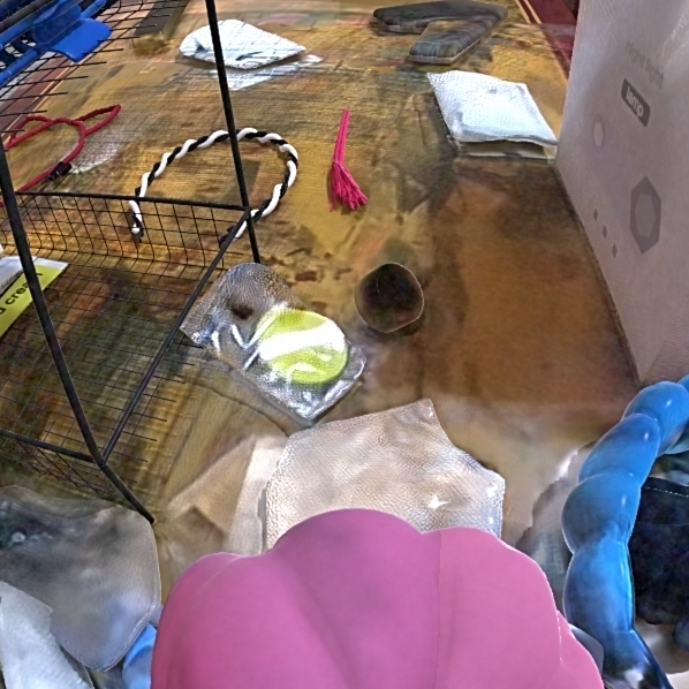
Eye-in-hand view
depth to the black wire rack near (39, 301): 178mm.
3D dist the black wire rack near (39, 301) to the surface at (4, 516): 137mm.
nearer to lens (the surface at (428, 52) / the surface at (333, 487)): The surface at (333, 487).
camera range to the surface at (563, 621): 103mm.
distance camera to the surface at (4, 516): 247mm.
